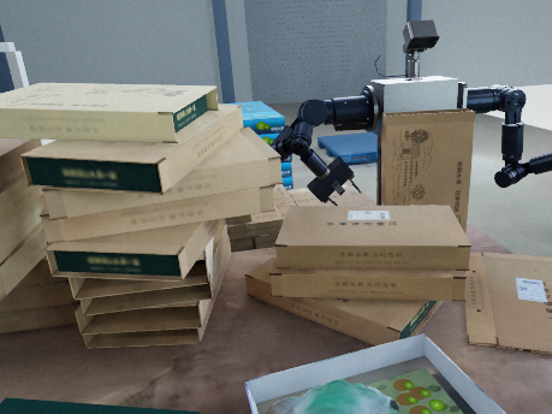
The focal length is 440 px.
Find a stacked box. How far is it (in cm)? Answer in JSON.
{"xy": [249, 199], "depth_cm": 112.1}
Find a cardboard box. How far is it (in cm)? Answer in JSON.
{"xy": [321, 281], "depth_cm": 123.0}
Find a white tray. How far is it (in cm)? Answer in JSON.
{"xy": [371, 371], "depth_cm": 106.7}
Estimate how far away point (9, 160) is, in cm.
117.4
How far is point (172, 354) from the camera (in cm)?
116.5
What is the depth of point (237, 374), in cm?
108.2
